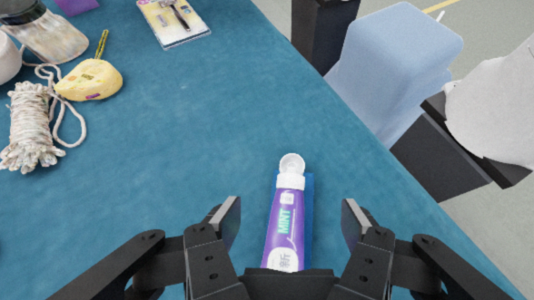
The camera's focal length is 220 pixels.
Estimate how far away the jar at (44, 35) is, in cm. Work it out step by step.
True size ≈ 7.8 cm
Opposite edges: (32, 52), (59, 15)
Apparent size = √((59 − 32)² + (52 − 15)²) = 46 px
Depth = focal length × true size / apparent size = 220 × 7.8 / 46 = 37.3 cm
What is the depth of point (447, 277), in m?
0.076
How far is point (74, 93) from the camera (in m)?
0.355
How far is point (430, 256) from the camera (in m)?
0.085
